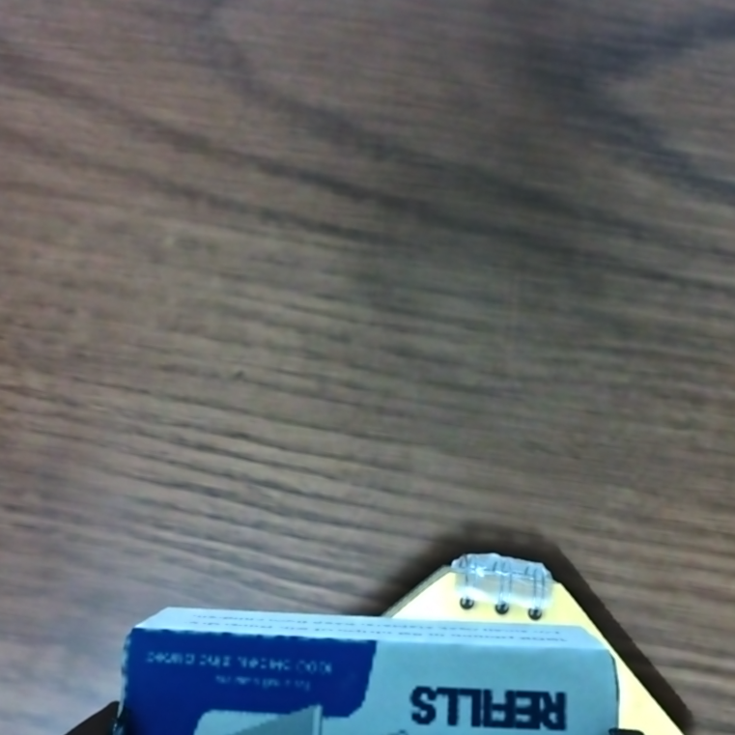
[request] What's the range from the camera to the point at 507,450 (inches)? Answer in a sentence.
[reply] Seen from the camera, the point at 507,450 lies at a depth of 8.5 inches.
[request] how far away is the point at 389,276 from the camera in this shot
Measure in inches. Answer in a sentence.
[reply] The camera is separated from the point at 389,276 by 8.7 inches.
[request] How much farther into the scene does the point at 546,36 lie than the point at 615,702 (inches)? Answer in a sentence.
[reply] Along the depth axis, the point at 546,36 lies beyond the point at 615,702 by 5.8 inches.
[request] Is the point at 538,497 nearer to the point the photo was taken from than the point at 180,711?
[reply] nope
